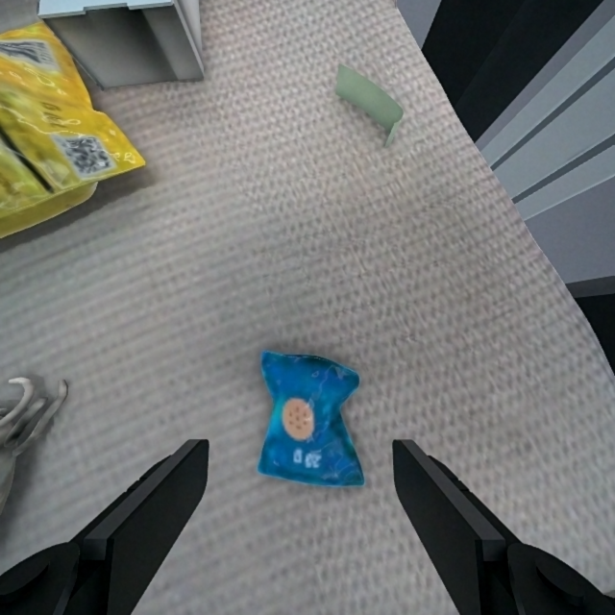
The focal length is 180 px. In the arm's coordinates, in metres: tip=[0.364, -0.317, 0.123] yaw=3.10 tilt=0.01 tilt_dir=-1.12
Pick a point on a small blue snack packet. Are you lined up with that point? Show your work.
Small blue snack packet: at (300, 433)
Going straight down, the gripper lands at: (303, 417)
Offset right in the picture ≈ -0.002 m
Offset up in the picture ≈ -0.010 m
Picture right, in the arm's axes = (cos(yaw), sin(yaw)) = (cos(3.10), sin(3.10)) = (-0.999, 0.042)
Picture up, in the arm's axes = (-sin(yaw), cos(yaw)) = (-0.042, -0.999)
Move = offset right × picture right + offset up × picture up = -0.002 × (-0.999, 0.042) + (-0.010) × (-0.042, -0.999) = (0.002, 0.010) m
Goal = tip + move = (0.364, -0.317) + (0.002, 0.010) = (0.366, -0.307) m
Length of the move = √(0.002² + 0.010²) = 0.010 m
Lined up (within 0.02 m)? 0.010 < 0.02, so yes
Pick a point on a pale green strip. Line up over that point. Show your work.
Pale green strip: at (381, 110)
Going straight down, the gripper lands at: (303, 417)
Offset right in the picture ≈ 0.065 m
Offset up in the picture ≈ 0.237 m
Picture right, in the arm's axes = (cos(yaw), sin(yaw)) = (cos(3.10), sin(3.10)) = (-0.999, 0.042)
Picture up, in the arm's axes = (-sin(yaw), cos(yaw)) = (-0.042, -0.999)
Move = offset right × picture right + offset up × picture up = 0.065 × (-0.999, 0.042) + 0.237 × (-0.042, -0.999) = (-0.075, -0.234) m
Goal = tip + move = (0.364, -0.317) + (-0.075, -0.234) = (0.289, -0.551) m
Length of the move = √((-0.075)² + (-0.234)²) = 0.246 m
Lined up to begin with (within 0.02 m)? 0.246 ≥ 0.02, so no
